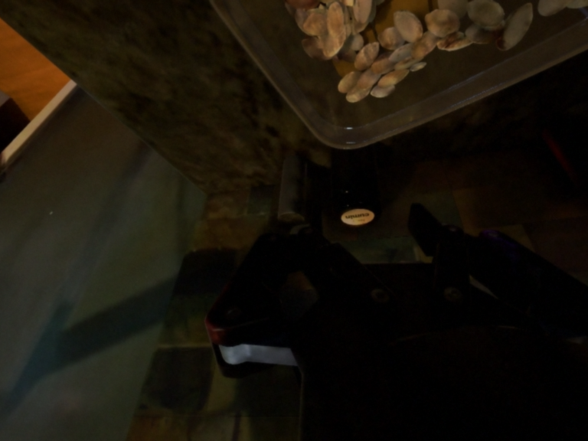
which is deeper the point at x=138, y=199 or the slim cylinder located at x=292, y=197
The point at x=138, y=199.
The point at x=423, y=395 or the point at x=64, y=356: which one is nearer the camera?
The point at x=423, y=395.
Is the point at x=272, y=105 at less than 10 centimetres from the camera?
No.
Which sits in front relative to the camera, the point at x=223, y=39 or the point at x=21, y=330?
The point at x=223, y=39.
Estimate how far from the lens the point at x=241, y=138 is.
Approx. 25.2 centimetres.
What's the 3D distance the slim cylinder located at x=292, y=197 to the point at x=423, y=395?
Approx. 21.0 centimetres.
